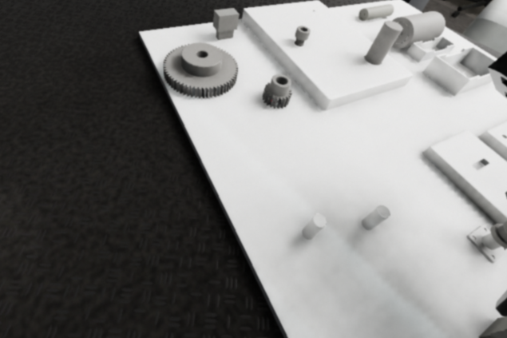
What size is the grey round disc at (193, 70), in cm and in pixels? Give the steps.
Real span ≈ 6.0 cm
Opposite edges: (163, 70), (237, 70)
Apparent span = 237 − 163 = 74 px
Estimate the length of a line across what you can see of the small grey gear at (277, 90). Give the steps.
Real span ≈ 2.6 cm
Opposite edges: (273, 106), (283, 75)
Apparent span = √((283 − 273)² + (106 − 75)²) = 33 px
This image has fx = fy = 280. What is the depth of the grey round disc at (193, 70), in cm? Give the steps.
Depth = focal length × real span ÷ apparent span = 280 × 6.0 ÷ 74 = 22.7 cm
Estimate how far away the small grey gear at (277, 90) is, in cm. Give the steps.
Depth = focal length × real span ÷ apparent span = 280 × 2.6 ÷ 33 = 22.1 cm
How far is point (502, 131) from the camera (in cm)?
23.3
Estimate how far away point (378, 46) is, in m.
0.252
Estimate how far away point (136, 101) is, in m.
0.220
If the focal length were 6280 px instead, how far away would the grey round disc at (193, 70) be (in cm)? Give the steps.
Depth = focal length × real span ÷ apparent span = 6280 × 6.0 ÷ 74 = 509.2 cm
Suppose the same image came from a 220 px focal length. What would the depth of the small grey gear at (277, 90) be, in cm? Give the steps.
Depth = focal length × real span ÷ apparent span = 220 × 2.6 ÷ 33 = 17.3 cm
